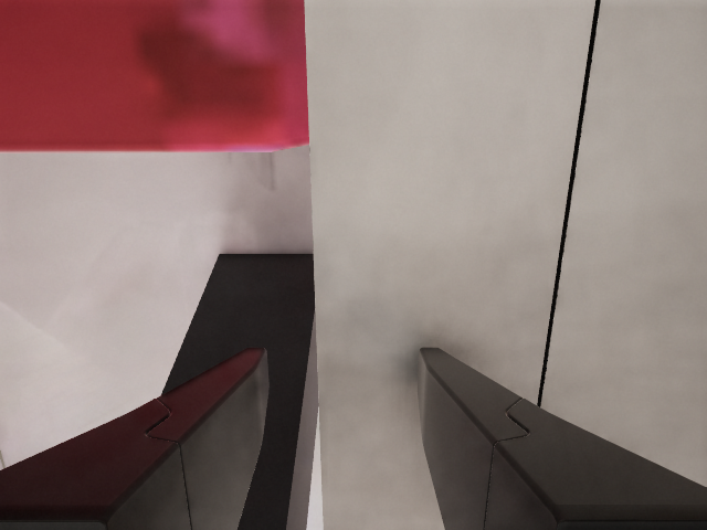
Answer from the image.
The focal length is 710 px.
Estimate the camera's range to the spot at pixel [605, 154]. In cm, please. 13.2 cm from the camera.
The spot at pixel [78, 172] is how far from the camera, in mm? The camera is 919 mm from the spot at pixel [78, 172].
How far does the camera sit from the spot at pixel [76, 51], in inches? About 16.6 in from the camera.
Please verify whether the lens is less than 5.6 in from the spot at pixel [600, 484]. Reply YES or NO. YES
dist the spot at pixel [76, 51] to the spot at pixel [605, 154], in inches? roughly 14.7 in
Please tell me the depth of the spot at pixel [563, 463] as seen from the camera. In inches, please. About 3.3 in from the camera.
